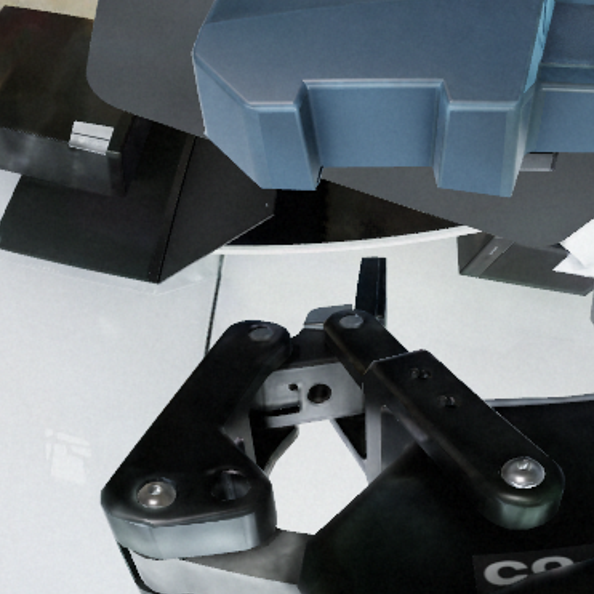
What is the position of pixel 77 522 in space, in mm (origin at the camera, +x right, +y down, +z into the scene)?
(-491, 508, 1148)

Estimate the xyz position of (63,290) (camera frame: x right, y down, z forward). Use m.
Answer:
(-0.589, 0.005, 1.365)

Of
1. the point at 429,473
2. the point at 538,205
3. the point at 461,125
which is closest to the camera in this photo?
the point at 429,473

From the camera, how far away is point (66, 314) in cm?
134.2

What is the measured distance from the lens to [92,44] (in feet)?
1.797

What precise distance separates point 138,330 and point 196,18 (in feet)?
3.195

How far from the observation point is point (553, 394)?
59.60 inches

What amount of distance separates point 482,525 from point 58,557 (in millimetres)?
1296

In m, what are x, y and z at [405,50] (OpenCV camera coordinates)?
(0.034, -0.079, 0.168)

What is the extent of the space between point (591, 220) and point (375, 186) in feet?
1.046

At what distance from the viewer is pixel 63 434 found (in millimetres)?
1223

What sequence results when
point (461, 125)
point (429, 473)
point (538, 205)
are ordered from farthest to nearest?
point (538, 205) → point (461, 125) → point (429, 473)

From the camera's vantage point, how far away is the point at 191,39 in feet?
1.740

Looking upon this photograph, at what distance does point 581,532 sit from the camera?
0.065 m

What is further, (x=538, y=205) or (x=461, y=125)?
(x=538, y=205)

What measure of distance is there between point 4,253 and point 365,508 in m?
1.509

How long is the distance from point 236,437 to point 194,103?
57.8cm

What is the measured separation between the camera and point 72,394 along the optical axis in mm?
1267

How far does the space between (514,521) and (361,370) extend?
0.044m

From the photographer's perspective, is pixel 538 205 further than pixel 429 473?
Yes

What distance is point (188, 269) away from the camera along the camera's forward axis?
4.806 ft

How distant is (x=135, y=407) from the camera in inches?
50.72
